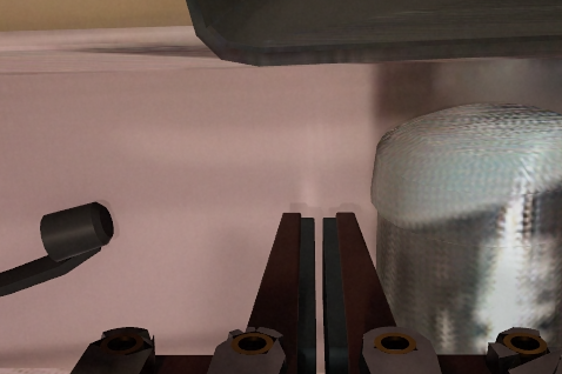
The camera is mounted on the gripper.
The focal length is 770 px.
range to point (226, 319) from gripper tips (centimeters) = 3.6
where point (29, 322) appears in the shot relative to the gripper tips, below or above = below
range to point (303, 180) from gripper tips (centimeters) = 2.1
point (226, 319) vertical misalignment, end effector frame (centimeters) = 2.3 down
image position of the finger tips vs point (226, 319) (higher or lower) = higher
